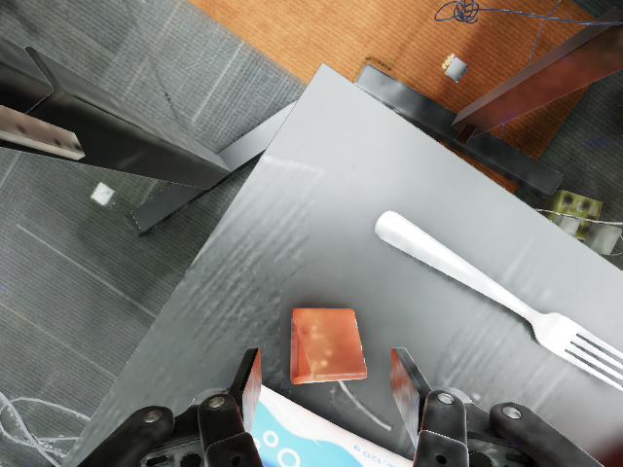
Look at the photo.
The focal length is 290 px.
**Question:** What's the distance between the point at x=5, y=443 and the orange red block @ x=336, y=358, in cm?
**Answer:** About 145.2 cm.

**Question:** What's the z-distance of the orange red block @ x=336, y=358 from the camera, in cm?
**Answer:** About 15.3 cm.

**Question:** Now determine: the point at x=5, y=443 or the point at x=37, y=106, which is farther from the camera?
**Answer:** The point at x=5, y=443.

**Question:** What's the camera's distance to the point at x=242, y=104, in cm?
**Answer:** About 87.8 cm.

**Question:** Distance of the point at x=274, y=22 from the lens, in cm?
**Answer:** About 85.9 cm.

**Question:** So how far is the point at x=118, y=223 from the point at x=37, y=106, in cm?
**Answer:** About 71.8 cm.

